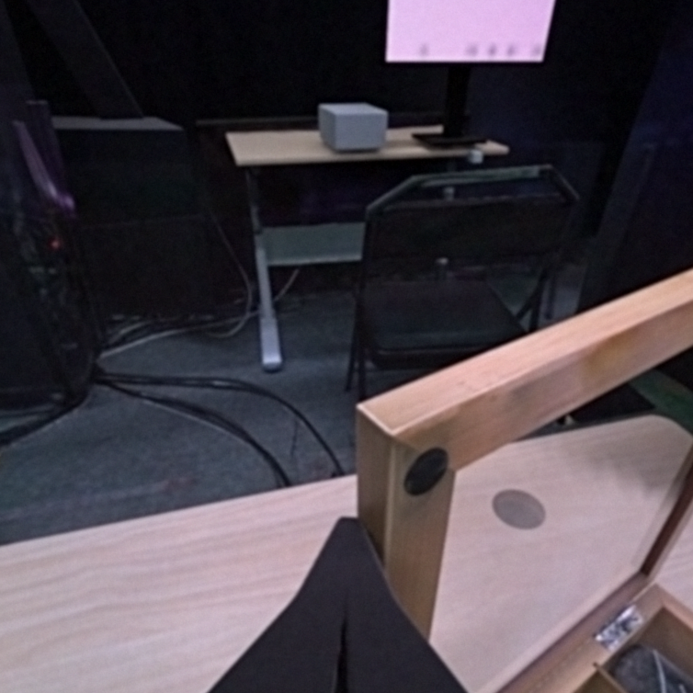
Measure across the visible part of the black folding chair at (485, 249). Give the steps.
Actual size ~ 48.5 cm
Edge pixels: (354, 303), (573, 214)
Size in pixels = sqrt((573 - 354)**2 + (303 - 214)**2) = 236 px
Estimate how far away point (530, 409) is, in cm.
10.5
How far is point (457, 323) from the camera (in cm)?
121.3
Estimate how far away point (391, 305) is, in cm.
130.7
